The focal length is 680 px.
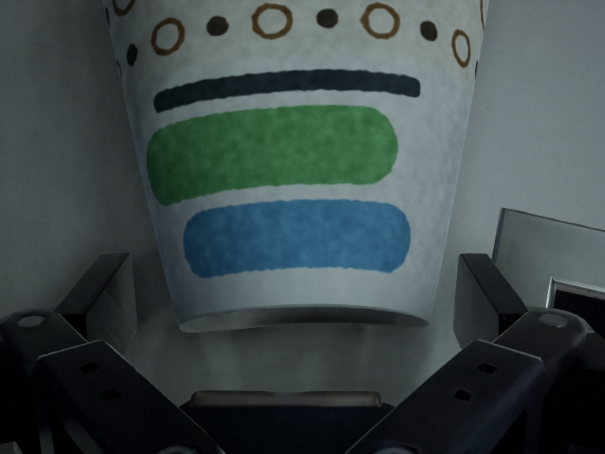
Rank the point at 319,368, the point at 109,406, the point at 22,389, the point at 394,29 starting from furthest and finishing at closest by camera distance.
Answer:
the point at 319,368
the point at 394,29
the point at 22,389
the point at 109,406

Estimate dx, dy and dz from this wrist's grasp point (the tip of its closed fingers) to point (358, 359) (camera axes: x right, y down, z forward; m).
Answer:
(0.018, 0.024, 0.005)

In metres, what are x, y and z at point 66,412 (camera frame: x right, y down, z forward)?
(-0.032, 0.025, 0.092)

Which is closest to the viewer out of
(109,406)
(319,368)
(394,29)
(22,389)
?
(109,406)

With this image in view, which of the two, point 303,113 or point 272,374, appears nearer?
point 303,113

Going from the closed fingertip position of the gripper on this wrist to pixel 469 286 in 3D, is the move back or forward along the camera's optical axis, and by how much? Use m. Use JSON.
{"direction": "back", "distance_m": 0.025}

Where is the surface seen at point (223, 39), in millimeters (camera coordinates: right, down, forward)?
(-17, -40, 147)

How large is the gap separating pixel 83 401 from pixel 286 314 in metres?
0.099

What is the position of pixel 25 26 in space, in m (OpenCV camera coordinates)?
(-0.083, -0.060, 0.206)

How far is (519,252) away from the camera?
19.0cm

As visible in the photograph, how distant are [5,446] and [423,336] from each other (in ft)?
0.386

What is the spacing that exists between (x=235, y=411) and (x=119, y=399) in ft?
0.062

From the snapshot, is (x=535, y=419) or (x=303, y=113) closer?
(x=535, y=419)

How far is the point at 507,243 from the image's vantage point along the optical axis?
0.623 ft

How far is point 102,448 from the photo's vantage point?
0.083 metres

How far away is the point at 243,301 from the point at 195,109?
4.3 centimetres

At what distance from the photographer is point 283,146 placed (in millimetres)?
139

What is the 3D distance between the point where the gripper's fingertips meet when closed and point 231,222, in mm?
49

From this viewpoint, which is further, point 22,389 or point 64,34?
point 64,34

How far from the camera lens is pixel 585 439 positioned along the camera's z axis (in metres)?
0.123

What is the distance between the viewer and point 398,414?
0.294 feet

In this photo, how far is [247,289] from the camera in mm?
132

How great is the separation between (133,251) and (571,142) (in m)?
0.129

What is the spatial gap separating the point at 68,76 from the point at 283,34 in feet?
0.285

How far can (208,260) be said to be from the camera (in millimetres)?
138

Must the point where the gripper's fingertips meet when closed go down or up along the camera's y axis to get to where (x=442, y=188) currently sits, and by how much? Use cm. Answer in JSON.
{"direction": "up", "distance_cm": 2.1}

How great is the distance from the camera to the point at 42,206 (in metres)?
0.196
